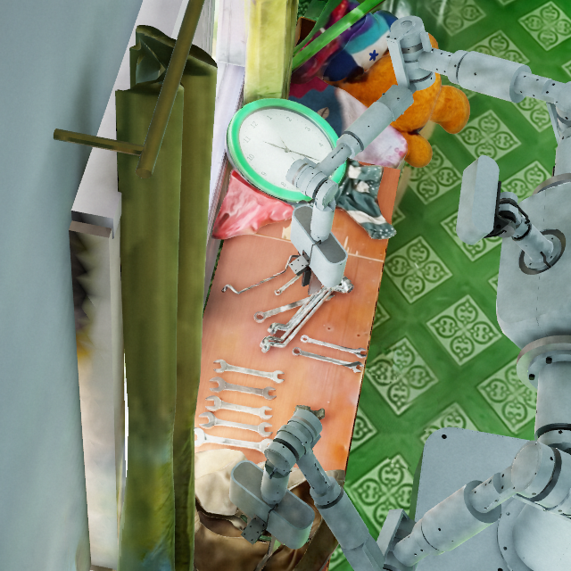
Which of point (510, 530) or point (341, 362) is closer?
point (341, 362)

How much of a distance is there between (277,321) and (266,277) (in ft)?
0.381

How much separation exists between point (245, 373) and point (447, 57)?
0.748 meters

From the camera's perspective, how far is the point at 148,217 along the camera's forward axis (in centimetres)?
164.1

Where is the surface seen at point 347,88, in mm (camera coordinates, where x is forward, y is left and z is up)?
(3488, -161, 510)

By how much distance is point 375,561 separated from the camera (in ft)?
7.279

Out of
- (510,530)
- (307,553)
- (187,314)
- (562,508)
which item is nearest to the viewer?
(187,314)

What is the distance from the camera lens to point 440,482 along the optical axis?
310.8cm

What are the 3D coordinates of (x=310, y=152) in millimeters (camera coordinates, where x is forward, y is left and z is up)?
(3057, -56, 303)

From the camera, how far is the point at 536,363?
215.7 centimetres

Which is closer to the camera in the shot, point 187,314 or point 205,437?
point 187,314

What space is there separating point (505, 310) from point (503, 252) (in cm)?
12.9

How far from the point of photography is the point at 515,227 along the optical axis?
2.151 m

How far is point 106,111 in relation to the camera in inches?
66.28

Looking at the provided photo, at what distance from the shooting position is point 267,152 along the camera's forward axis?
3.010 meters

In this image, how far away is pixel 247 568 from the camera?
2465mm

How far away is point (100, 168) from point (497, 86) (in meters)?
1.119
